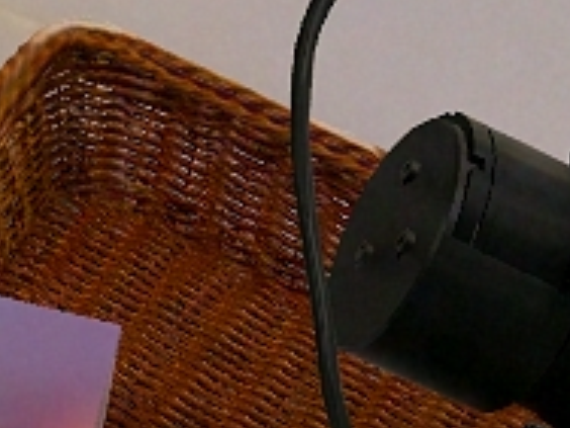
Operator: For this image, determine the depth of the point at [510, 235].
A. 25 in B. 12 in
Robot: A
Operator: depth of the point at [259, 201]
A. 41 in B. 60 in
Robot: A
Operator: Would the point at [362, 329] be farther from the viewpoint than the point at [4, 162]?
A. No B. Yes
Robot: A
